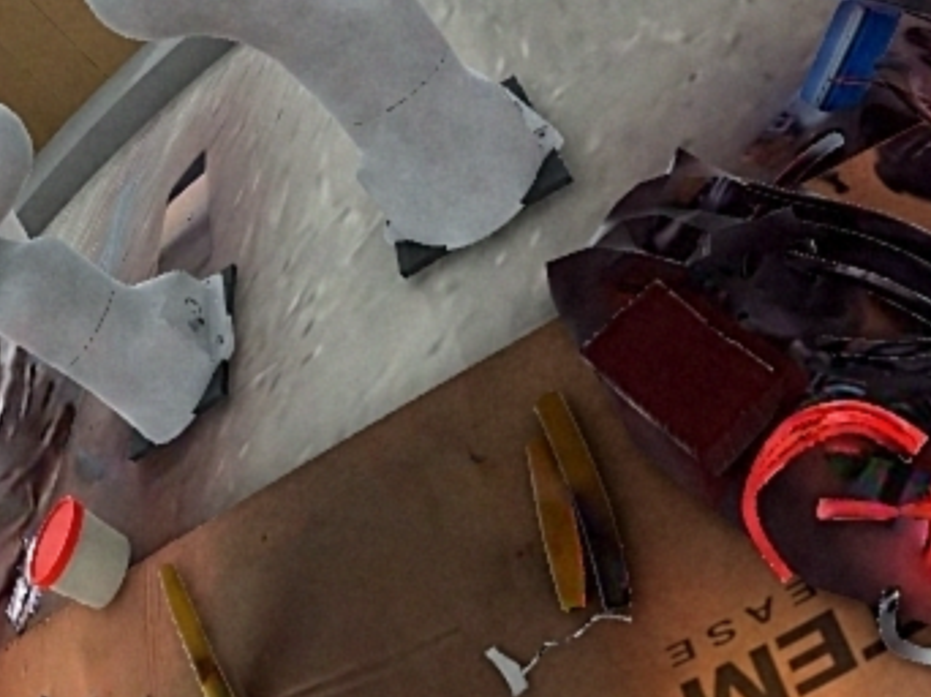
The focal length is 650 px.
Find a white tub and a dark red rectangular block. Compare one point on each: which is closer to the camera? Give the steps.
White tub: at (88, 586), depth ≈ 50.8 cm
Dark red rectangular block: at (665, 338), depth ≈ 33.5 cm
Comparison: 33.5 < 50.8
Answer: dark red rectangular block
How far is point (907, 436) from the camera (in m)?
0.263
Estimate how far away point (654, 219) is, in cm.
41.6
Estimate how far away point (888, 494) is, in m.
0.273
